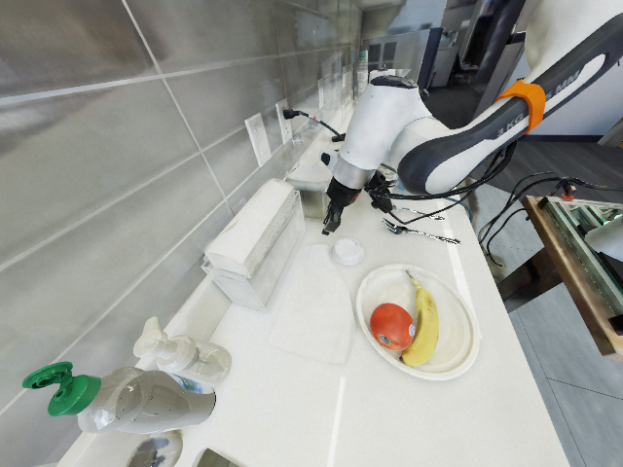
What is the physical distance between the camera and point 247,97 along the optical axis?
414 mm

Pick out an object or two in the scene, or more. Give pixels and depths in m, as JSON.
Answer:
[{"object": "white paper towel", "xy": [312, 290], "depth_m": 0.443}, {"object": "red fruit", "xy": [389, 332], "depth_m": 0.307}, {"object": "dish soap bottle", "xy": [133, 400], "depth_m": 0.192}, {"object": "clear paper towel holder", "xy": [293, 221], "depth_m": 0.482}, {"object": "yellow banana", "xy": [427, 322], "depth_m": 0.340}]

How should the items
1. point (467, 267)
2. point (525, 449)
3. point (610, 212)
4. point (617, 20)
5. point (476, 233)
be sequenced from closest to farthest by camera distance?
point (617, 20)
point (525, 449)
point (467, 267)
point (610, 212)
point (476, 233)

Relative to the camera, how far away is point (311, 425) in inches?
11.24

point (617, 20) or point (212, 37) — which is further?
point (212, 37)

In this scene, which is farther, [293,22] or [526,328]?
[526,328]

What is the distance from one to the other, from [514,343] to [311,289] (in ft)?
1.309

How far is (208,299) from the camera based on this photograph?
0.370 meters

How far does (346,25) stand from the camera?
1.121 m

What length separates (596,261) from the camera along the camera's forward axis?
1.576 feet

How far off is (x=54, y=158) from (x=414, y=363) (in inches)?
20.95

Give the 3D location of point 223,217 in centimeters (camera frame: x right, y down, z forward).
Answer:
(-19.5, -3.6, 39.9)

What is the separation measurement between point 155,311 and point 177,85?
0.354 meters

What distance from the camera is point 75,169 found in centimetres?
19.1

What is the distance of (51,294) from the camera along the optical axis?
0.188 m

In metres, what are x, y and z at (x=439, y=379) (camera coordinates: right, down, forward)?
(0.209, 0.239, 0.294)

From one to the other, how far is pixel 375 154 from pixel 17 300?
470 millimetres

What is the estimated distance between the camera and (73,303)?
8.03 inches
